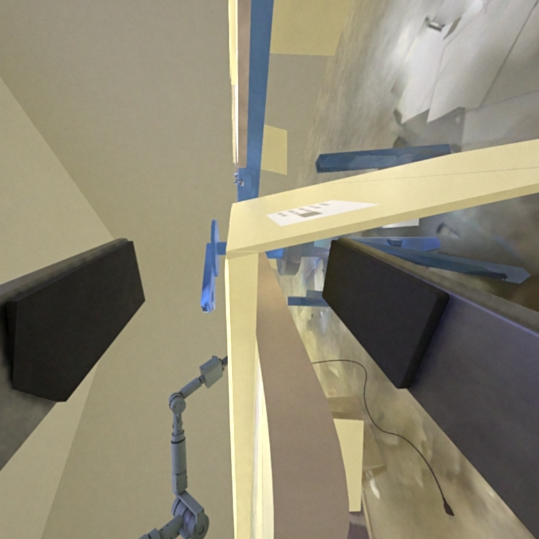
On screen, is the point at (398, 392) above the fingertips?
No
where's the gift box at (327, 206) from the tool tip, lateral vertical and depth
0.049 metres right, 0.025 metres up, 0.025 metres forward
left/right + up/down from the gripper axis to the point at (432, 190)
0.087 metres right, 0.033 metres up
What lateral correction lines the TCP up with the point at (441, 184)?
0.097 metres right
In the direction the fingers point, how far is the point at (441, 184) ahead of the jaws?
About 0.015 metres
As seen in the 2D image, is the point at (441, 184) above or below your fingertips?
Above
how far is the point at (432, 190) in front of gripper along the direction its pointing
About 0.007 metres
